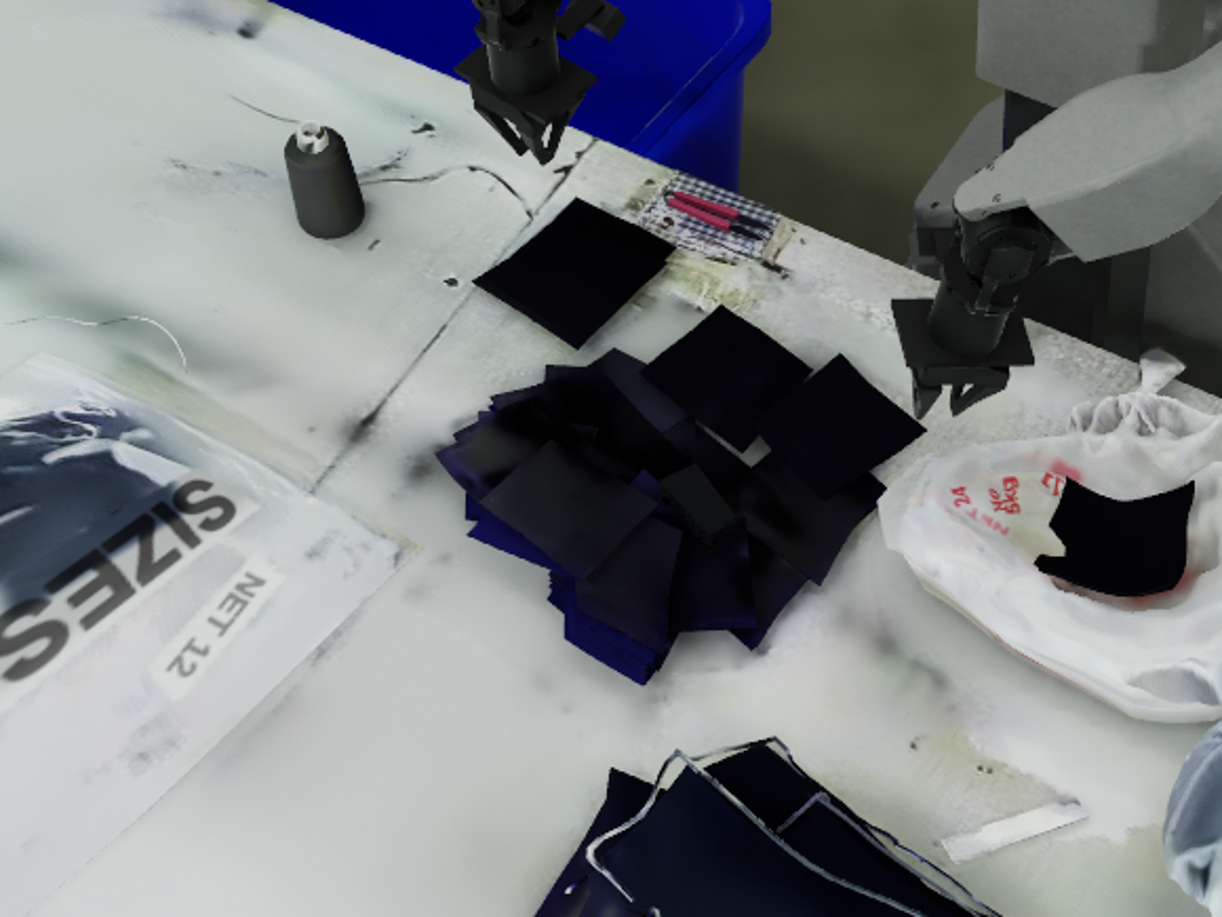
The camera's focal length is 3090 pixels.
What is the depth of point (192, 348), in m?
2.716
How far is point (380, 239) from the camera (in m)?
2.795
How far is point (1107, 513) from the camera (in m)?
2.553
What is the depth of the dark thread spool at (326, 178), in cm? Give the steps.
Actual size ≈ 5.9 cm
Opposite edges: (291, 187), (355, 171)
Size in pixels = √((355 − 291)² + (187 − 171)²) = 66 px
Distance = focal length × actual size ÷ size in pixels = 3090 × 5.9 ÷ 66 = 276.2 cm
